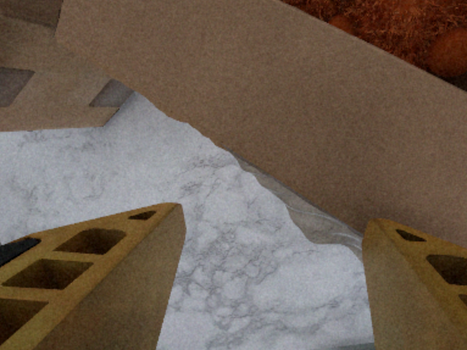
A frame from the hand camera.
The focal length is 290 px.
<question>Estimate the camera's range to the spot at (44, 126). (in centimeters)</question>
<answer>30.9</answer>
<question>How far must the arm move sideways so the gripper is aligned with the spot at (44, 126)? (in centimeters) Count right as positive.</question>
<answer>-25.0</answer>
